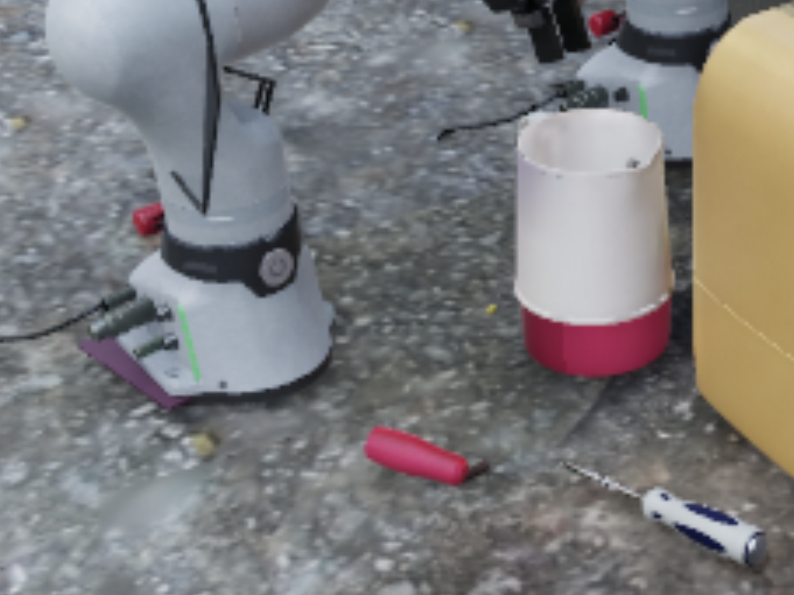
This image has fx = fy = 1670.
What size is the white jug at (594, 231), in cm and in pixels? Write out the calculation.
True span ≈ 20.5 cm
Edges: (594, 109), (594, 325)
Apparent span = 325 − 109 = 216 px
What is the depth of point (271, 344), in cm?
148.4
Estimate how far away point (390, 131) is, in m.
2.003
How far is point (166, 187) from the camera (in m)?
1.412
